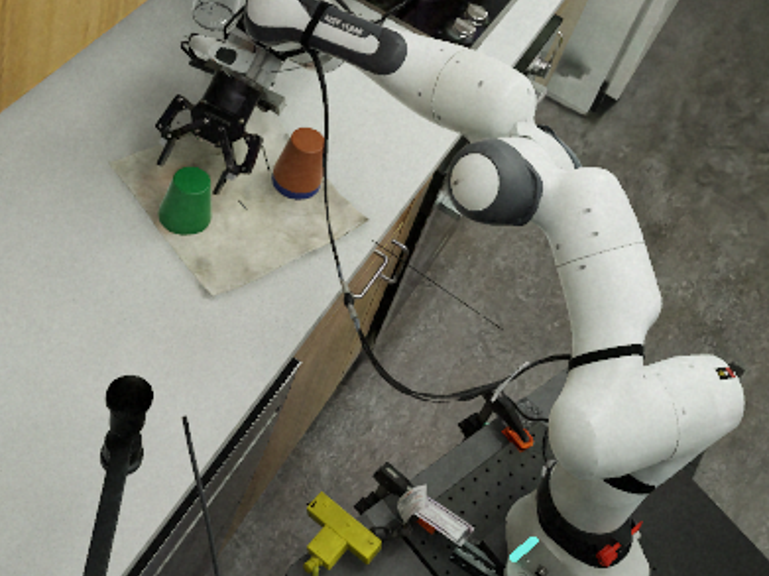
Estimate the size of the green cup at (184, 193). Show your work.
Real span ~ 10.1 cm
Opposite edges: (184, 167), (184, 235)
Span in pixels = 235 - 167 = 68 px
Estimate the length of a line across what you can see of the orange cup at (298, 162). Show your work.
Real span ~ 10.1 cm
Opposite edges: (297, 192), (300, 128)
Span in pixels = sqrt((300 - 297)**2 + (192 - 128)**2) = 64 px
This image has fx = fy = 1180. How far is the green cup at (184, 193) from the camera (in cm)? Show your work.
Distance = focal length * real span / span in pixels = 1180 * 10.1 / 68 = 175.3 cm
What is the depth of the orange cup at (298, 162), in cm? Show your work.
Distance = focal length * real span / span in pixels = 1180 * 10.1 / 64 = 186.2 cm
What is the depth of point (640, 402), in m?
1.33
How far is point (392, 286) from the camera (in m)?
2.41
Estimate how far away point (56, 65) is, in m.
1.21
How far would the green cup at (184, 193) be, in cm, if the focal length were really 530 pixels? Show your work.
Distance = focal length * real span / span in pixels = 530 * 10.1 / 68 = 78.7 cm
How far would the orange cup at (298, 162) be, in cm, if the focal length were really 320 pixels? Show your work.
Distance = focal length * real span / span in pixels = 320 * 10.1 / 64 = 50.5 cm
